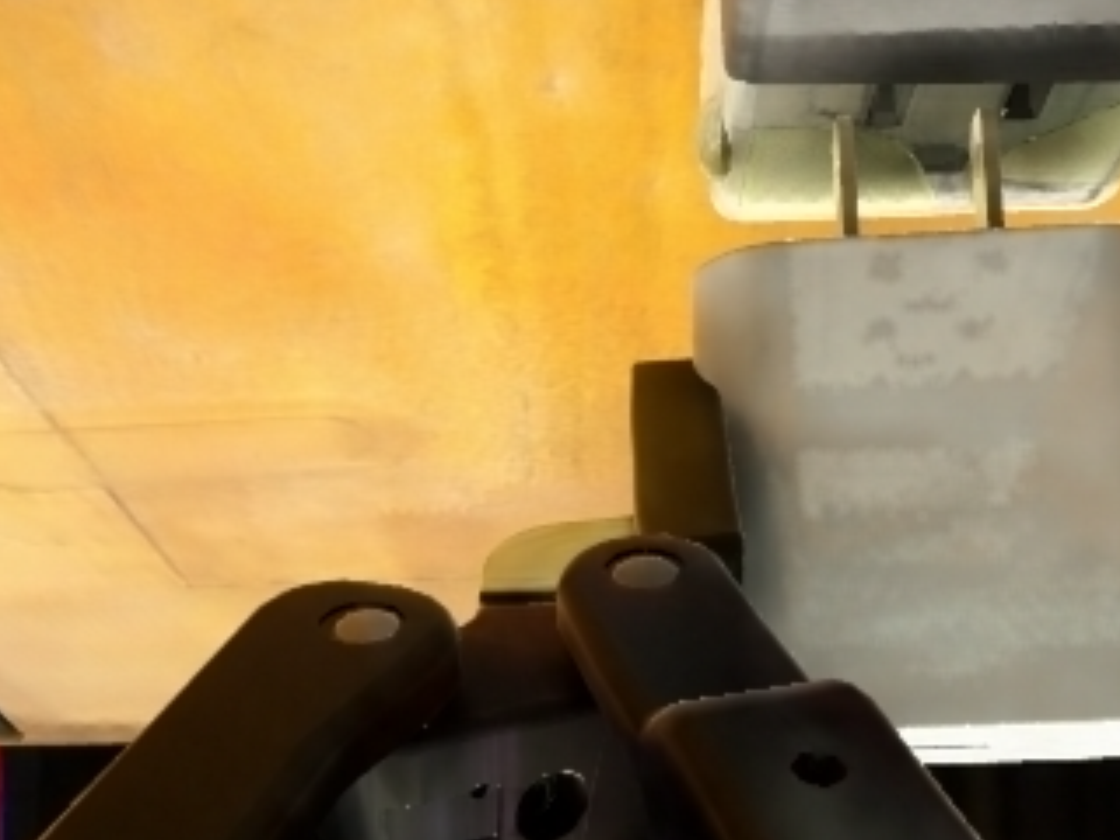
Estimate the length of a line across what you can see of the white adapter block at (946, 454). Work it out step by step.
Actual size ≈ 4.5 cm
Endpoints: (928, 231), (972, 762)
Size in the image = √((972 - 928)² + (762 - 231)²) = 533 px
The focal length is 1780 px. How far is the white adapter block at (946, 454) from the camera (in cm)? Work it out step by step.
Depth = focal length × actual size / size in the image = 1780 × 4.5 / 533 = 15.0 cm
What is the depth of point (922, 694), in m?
0.141
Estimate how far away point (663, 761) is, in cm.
9.8
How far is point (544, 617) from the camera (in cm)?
12.4
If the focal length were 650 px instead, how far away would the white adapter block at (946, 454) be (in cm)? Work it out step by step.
Depth = focal length × actual size / size in the image = 650 × 4.5 / 533 = 5.5 cm
